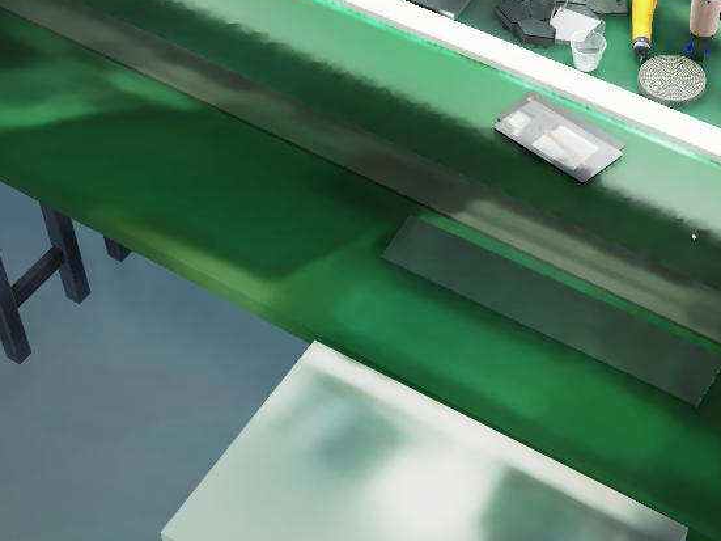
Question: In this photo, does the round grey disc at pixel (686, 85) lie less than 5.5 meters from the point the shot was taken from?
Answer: Yes

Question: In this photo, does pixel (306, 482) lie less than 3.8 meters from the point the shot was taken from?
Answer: Yes

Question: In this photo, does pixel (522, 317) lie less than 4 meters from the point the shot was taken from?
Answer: Yes

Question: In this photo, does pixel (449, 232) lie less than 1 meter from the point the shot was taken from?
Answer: No

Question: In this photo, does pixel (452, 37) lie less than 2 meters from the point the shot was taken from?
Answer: No

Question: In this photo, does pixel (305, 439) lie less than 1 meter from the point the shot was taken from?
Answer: No

